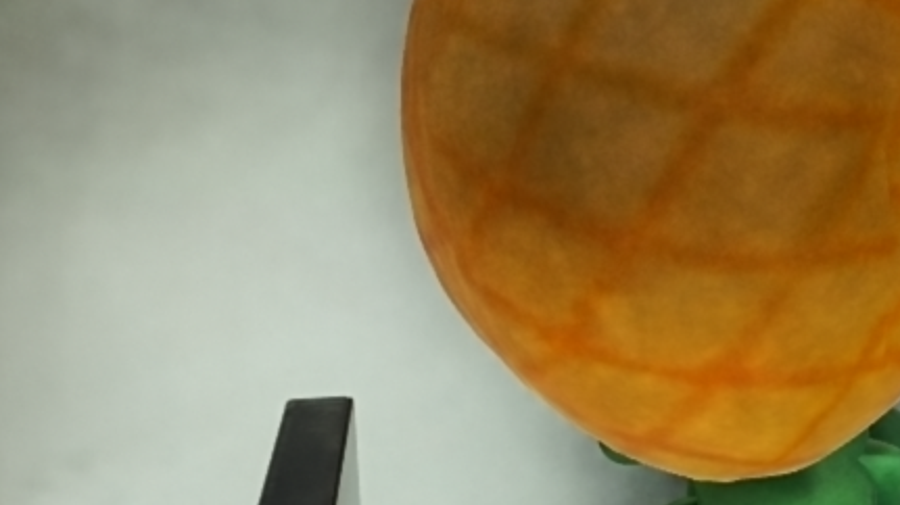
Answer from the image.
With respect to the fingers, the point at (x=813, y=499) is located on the right.
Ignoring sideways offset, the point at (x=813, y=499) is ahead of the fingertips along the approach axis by 53 millimetres.
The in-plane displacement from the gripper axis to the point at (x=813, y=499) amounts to 23 millimetres right and 39 millimetres down.
